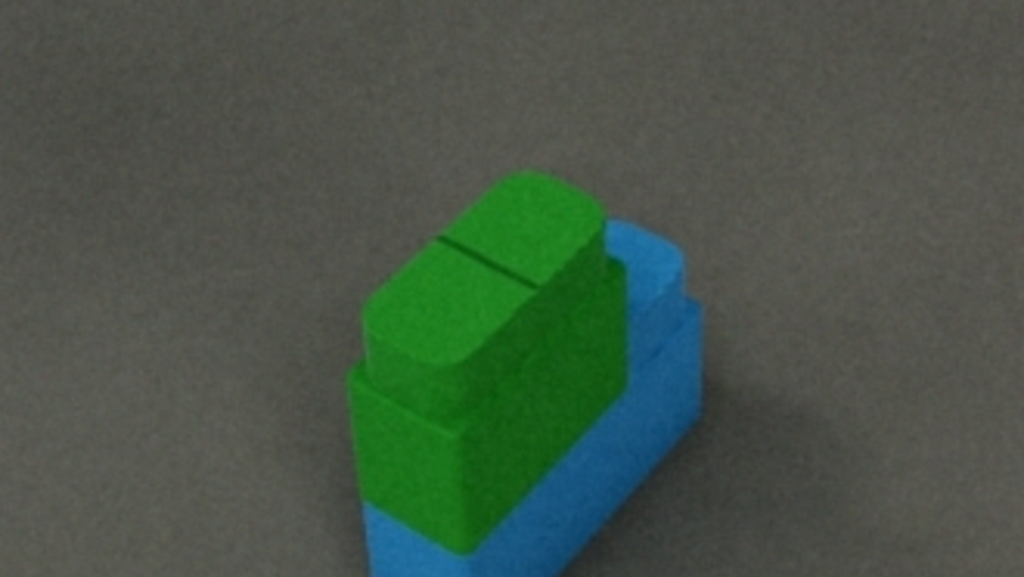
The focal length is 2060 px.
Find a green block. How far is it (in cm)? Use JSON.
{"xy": [429, 386], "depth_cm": 40.7}
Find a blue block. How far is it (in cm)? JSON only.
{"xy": [650, 429], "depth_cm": 49.1}
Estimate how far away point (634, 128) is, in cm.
59.7
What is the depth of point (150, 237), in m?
0.566
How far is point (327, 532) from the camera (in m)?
0.489
